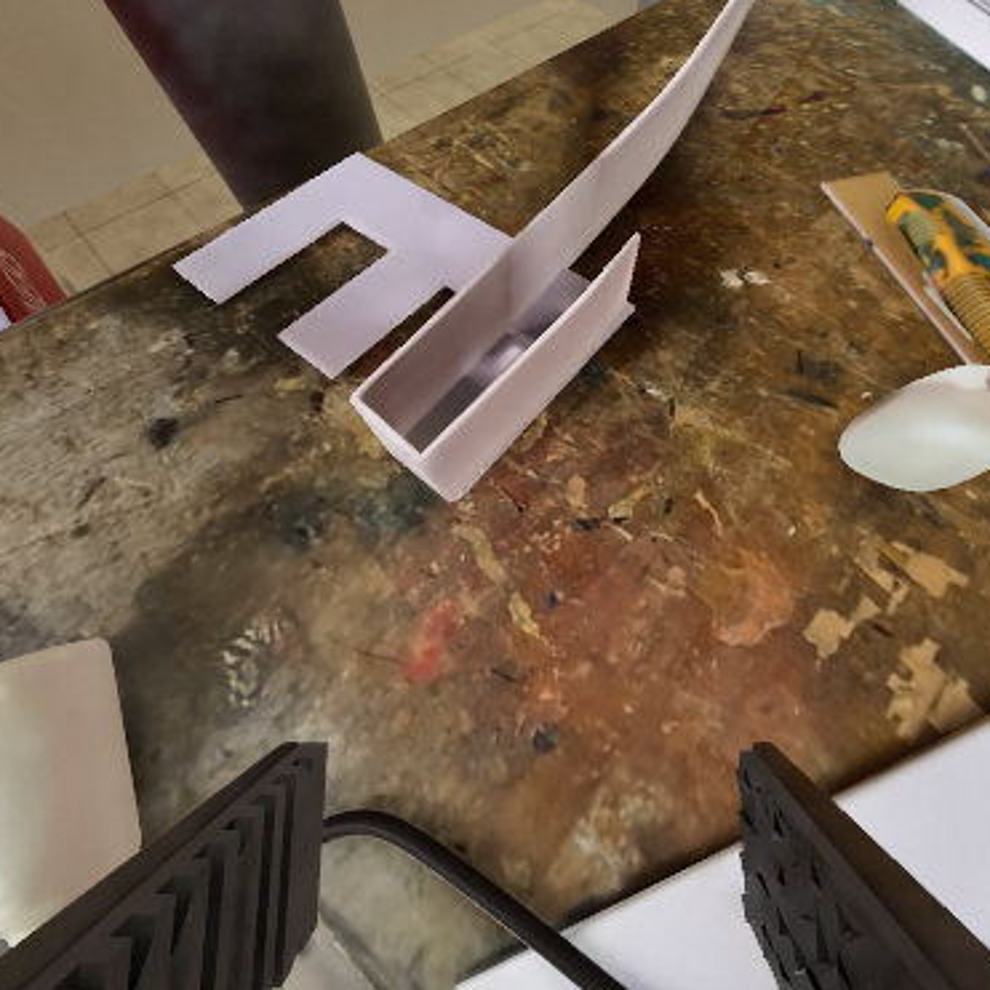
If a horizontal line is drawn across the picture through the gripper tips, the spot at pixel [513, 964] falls below it.
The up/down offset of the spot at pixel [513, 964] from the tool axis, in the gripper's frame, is 8.3 cm down.
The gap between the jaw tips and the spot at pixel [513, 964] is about 11.2 cm.
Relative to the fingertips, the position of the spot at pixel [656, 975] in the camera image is lower.
